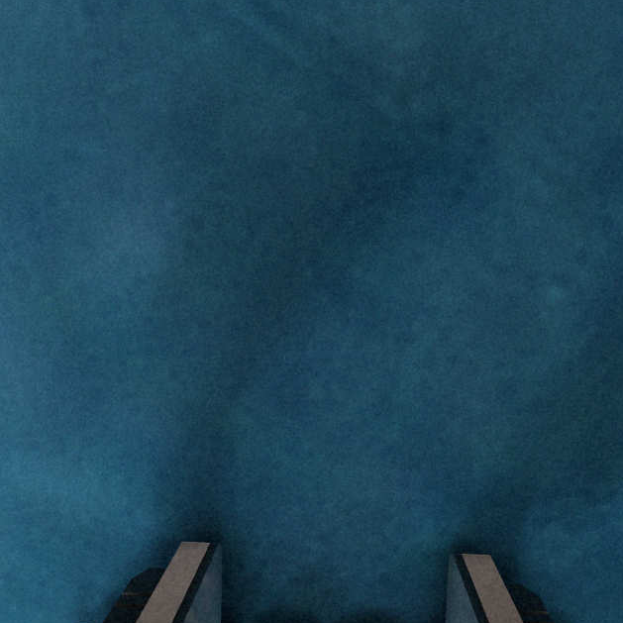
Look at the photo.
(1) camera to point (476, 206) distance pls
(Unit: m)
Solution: 0.131 m
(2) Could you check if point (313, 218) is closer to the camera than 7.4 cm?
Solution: no
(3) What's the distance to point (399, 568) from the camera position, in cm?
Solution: 15.2 cm
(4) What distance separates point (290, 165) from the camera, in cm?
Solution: 13.1 cm
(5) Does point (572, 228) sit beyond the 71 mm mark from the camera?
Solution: yes
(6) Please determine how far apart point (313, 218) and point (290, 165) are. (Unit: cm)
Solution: 0.9 cm
